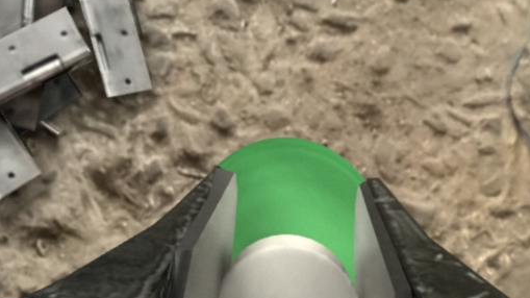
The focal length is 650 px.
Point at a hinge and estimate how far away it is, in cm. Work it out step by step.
Pixel: (105, 1)
Opposite edges: (88, 28), (133, 16)
Span in pixels = √((133 - 88)² + (28 - 16)²) = 47 px
Physical span ≈ 3.3 cm
Distance = focal length · physical span / span in pixels = 650 · 3.3 / 47 = 45.6 cm
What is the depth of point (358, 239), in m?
0.141
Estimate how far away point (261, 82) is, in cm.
47.9
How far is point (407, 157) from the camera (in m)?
0.478
